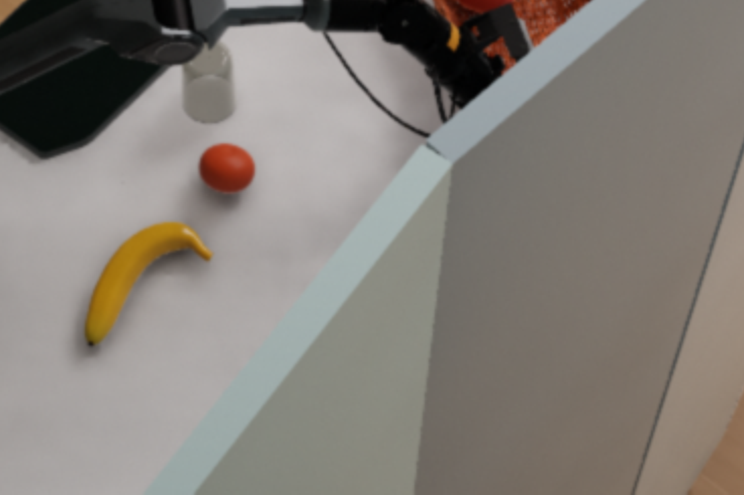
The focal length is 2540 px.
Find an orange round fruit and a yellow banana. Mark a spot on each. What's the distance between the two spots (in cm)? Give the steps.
Orange round fruit: at (235, 160), depth ≈ 290.6 cm
Yellow banana: at (128, 261), depth ≈ 285.6 cm
Difference in the image plane ≈ 16.3 cm
Depth difference = 290.6 − 285.6 = 5.0 cm
Distance = √(difference in the image plane² + depth difference²) = √(16.3² + 5.0²) = 17.0 cm
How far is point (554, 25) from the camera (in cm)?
304.9
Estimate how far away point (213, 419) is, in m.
1.564
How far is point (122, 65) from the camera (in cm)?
301.6
